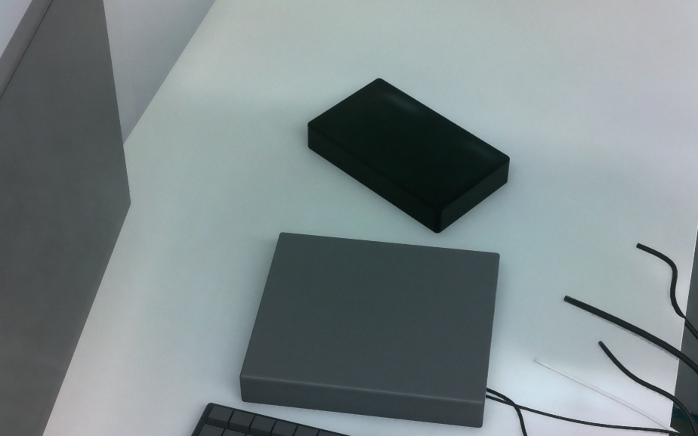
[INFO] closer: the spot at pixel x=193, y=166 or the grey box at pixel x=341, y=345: grey box at pixel x=341, y=345
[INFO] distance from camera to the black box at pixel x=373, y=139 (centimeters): 147
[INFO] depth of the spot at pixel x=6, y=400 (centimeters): 96
